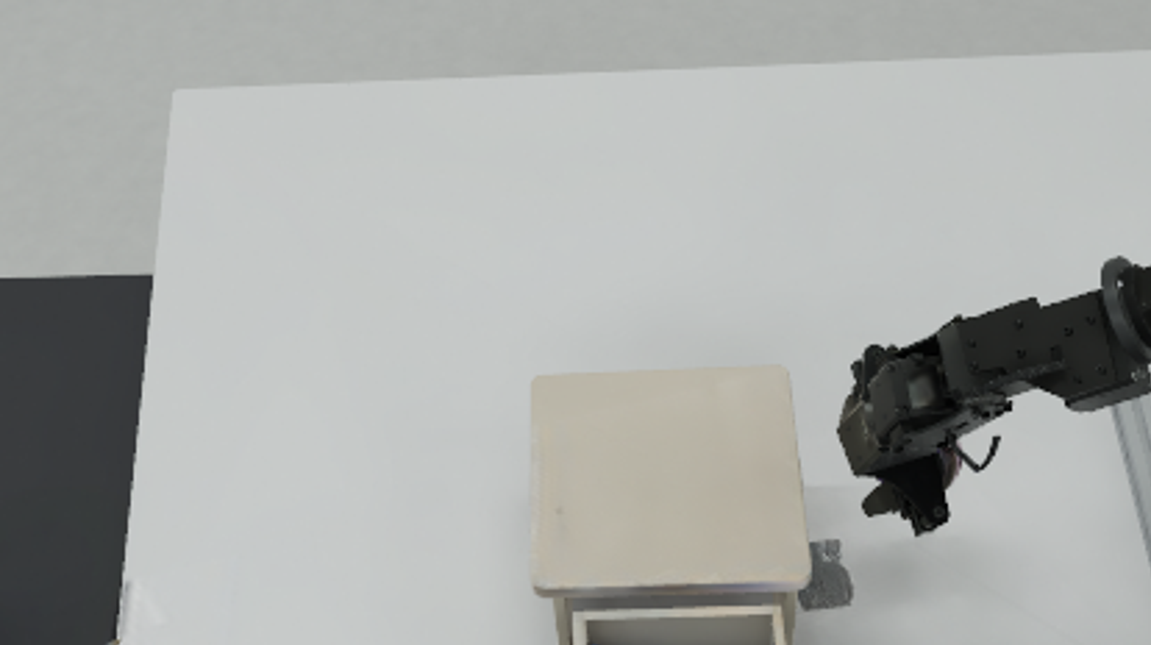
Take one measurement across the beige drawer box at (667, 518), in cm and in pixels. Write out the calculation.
Actual span ~ 15.0 cm
Edge pixels: (531, 523), (806, 513)
Apparent span = sqrt((806 - 531)**2 + (523 - 513)**2) = 275 px
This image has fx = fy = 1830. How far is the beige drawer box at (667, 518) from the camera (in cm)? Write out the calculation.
Distance from the camera = focal length * actual span / apparent span = 1830 * 15.0 / 275 = 99.8 cm
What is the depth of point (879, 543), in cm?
110.9
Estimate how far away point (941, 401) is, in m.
0.878
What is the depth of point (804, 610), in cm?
108.3
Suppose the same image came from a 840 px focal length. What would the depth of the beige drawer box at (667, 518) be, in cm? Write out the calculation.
Distance from the camera = focal length * actual span / apparent span = 840 * 15.0 / 275 = 45.8 cm
